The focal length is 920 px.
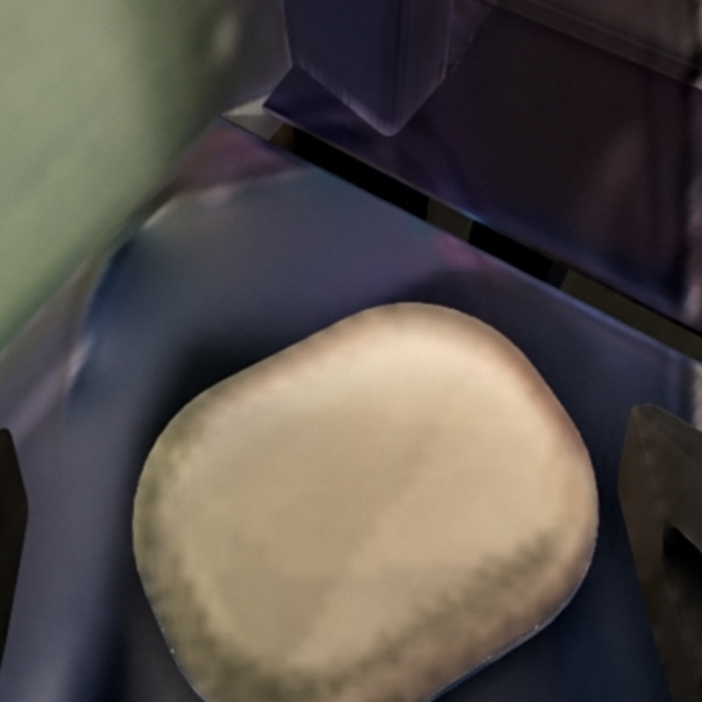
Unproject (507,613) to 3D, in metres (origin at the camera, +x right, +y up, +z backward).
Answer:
(0.019, -0.031, -0.114)

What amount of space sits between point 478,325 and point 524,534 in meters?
0.030

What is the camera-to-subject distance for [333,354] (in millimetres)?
126

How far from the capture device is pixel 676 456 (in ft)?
0.334

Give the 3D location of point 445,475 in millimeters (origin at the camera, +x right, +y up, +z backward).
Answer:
(12, -15, -118)

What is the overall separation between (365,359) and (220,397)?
20 mm

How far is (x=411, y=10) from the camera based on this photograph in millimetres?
149

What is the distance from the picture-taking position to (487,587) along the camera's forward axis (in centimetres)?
11.3

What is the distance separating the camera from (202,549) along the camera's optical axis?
11.4 cm

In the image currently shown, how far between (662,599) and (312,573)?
40 mm

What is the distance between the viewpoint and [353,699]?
109mm

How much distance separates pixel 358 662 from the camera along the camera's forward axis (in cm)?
10.9

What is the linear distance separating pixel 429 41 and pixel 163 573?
0.340 ft

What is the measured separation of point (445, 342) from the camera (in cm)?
12.6
